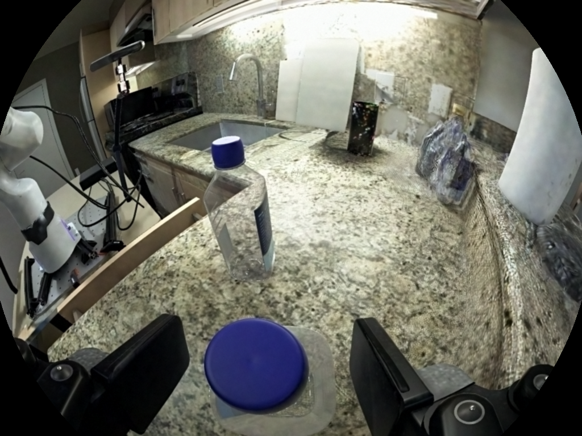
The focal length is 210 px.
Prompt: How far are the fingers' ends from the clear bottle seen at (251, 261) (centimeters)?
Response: 17.9 centimeters.

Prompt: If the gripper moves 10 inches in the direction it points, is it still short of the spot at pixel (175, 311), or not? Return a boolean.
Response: false

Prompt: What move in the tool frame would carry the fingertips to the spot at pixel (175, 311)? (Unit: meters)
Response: You'd move 0.144 meters left, 0.083 meters down and 0.166 meters forward.

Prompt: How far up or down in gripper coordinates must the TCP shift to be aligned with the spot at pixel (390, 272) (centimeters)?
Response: The TCP, moving up or down in gripper coordinates to center on the spot at pixel (390, 272), needs to go 3.8 centimeters down.

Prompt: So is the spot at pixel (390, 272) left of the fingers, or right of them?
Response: Easy: right.

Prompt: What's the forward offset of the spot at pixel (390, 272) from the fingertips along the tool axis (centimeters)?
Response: 21.1 centimeters or so.

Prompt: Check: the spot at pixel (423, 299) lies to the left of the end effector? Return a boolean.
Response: false

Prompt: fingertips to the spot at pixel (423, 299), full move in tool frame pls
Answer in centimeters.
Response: Using the gripper's own axes, the move from the fingertips to the spot at pixel (423, 299) is 19.0 centimeters right, 7.1 centimeters down and 17.1 centimeters forward.

